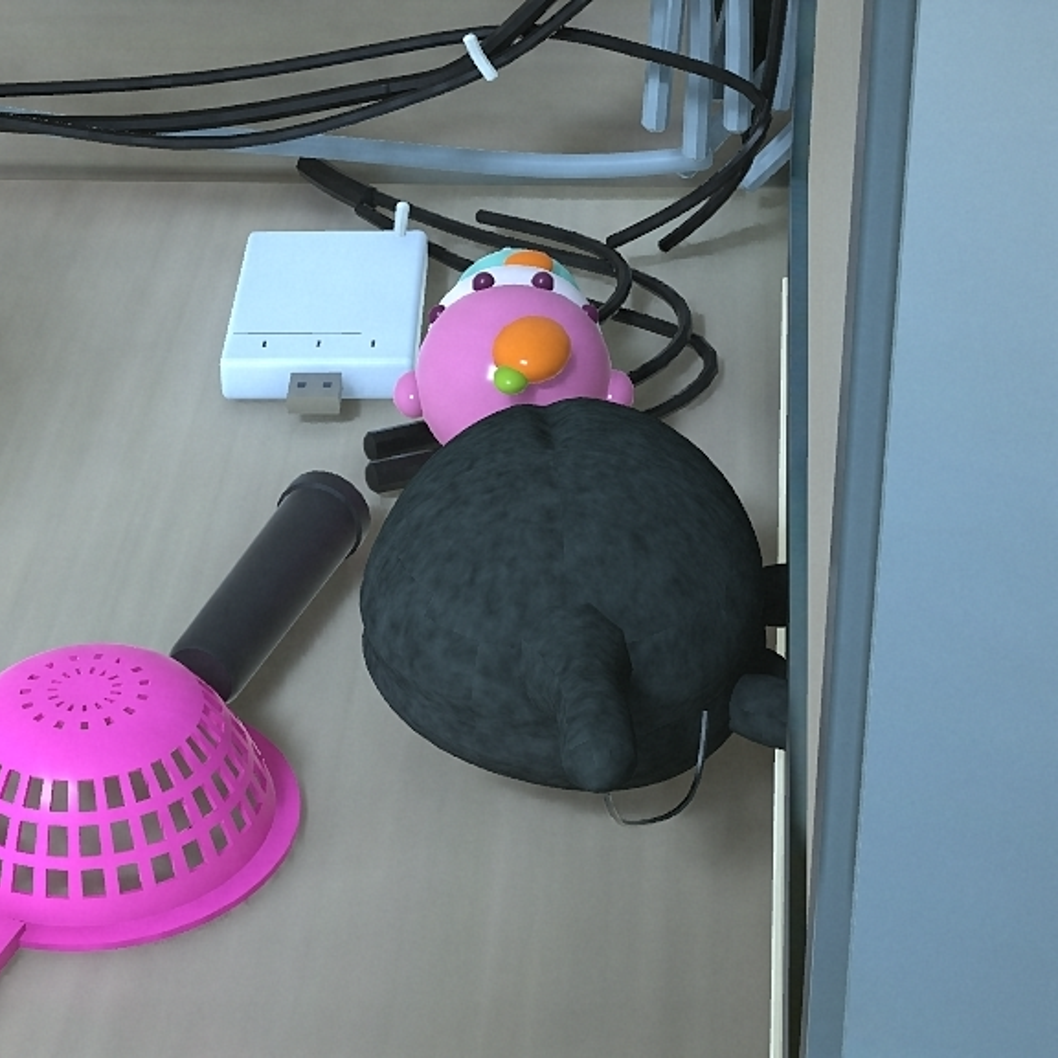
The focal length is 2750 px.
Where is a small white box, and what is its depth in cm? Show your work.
Location: (348, 338)
Opposite edges: (230, 321), (422, 321)
Apparent size = 422 - 230 = 192 px
Physical size ≈ 4.6 cm
Depth = focal length · physical size / apparent size = 2750 · 4.6 / 192 = 65.9 cm
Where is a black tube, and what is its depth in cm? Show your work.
Location: (234, 618)
Opposite edges: (241, 554), (306, 607)
Apparent size = √((306 - 241)² + (607 - 554)²) = 84 px
Physical size ≈ 1.7 cm
Depth = focal length · physical size / apparent size = 2750 · 1.7 / 84 = 55.7 cm
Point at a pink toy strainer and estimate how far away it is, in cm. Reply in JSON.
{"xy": [76, 754], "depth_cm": 49.0}
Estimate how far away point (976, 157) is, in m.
0.26
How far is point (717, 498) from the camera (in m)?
0.51
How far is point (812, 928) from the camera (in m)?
0.32
